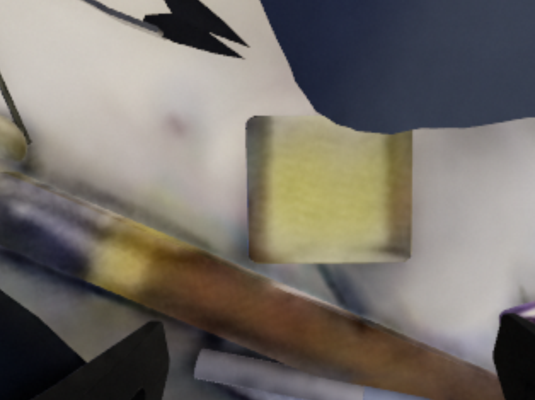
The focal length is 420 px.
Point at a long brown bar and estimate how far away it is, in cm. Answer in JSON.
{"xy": [133, 259], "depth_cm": 15.9}
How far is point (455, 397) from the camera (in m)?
0.162
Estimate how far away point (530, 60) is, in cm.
6.9
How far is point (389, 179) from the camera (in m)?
0.152
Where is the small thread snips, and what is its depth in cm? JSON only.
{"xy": [191, 12], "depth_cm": 15.4}
